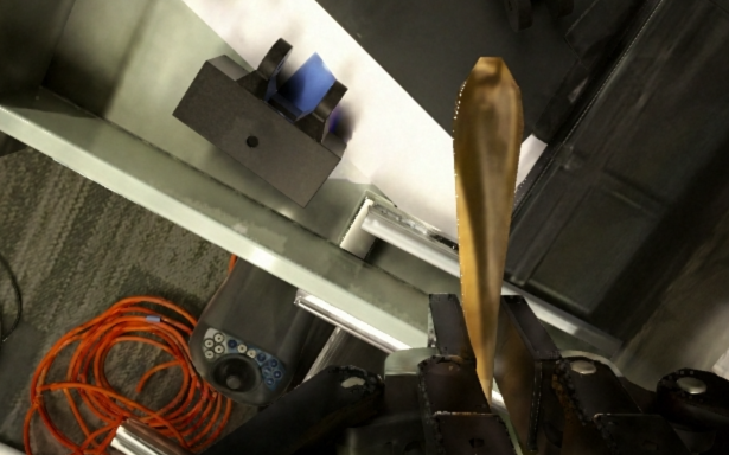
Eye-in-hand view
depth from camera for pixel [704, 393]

Its depth is about 118 mm.

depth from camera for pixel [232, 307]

Its depth is about 1037 mm.

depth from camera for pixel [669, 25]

Its depth is about 292 mm.

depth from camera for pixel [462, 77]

Its depth is about 335 mm.

